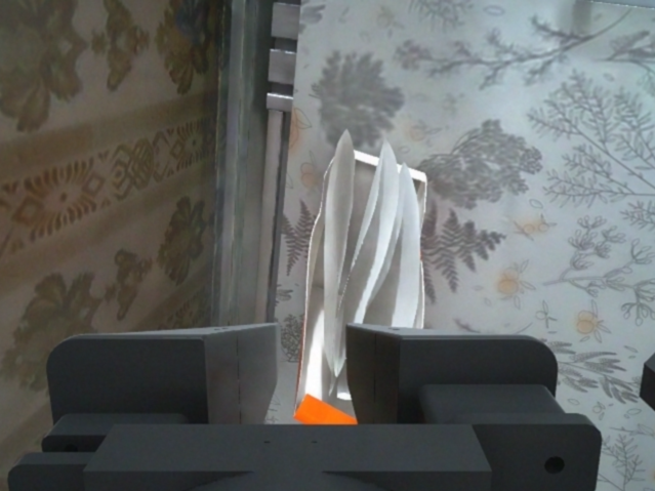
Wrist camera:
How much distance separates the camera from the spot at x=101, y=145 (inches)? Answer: about 11.6 in
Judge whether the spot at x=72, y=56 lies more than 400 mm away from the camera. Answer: no
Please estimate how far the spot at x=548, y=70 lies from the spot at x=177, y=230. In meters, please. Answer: about 0.264 m
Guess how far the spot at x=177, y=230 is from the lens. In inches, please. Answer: about 15.7 in
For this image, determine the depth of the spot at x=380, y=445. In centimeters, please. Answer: about 7.0 cm
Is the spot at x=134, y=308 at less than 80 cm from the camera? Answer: yes
